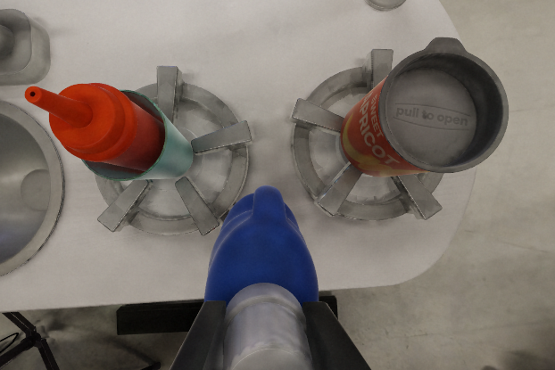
Operator: How far is the red bottle seen at x=93, y=134 laterally from where the fingertips are? Use a full sentence.
Robot: Seen from the wrist camera, the red bottle seen at x=93, y=134 is offset from the fingertips by 68 millimeters to the left.
Operator: In the left-right direction, how far is the can seen at x=379, y=156 from the fingers? Use a full sentence.
Robot: The side offset from the fingertips to the can seen at x=379, y=156 works out to 71 millimeters to the right.
Operator: relative position of the blue detergent bottle seen at x=256, y=229 wrt fingertips in gripper coords
Use a full sentence.
Robot: Relative to the gripper's fingertips, the blue detergent bottle seen at x=256, y=229 is positioned 2 millimeters to the left, 28 millimeters up and 14 millimeters forward.
Operator: What's the camera's distance to the can seen at x=379, y=156? Use a full sentence.
Robot: Measured from the camera, the can seen at x=379, y=156 is 131 millimeters away.
